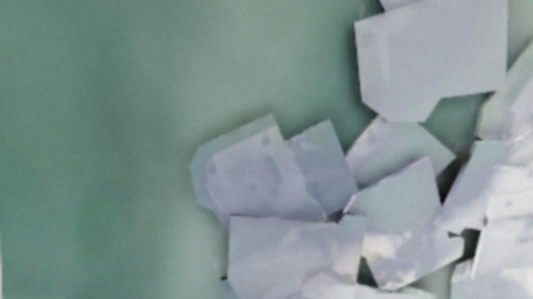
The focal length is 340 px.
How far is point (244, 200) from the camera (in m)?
0.13
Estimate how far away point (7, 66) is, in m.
0.11
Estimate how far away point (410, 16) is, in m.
0.11
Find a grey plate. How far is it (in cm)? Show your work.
Pixel: (413, 82)
Endpoints: (421, 0), (458, 95)
Size in the image = sqrt((458 - 421)^2 + (95 - 0)^2) = 102 px
True size ≈ 3.4 cm
Depth = focal length * true size / size in the image = 340 * 3.4 / 102 = 11.3 cm
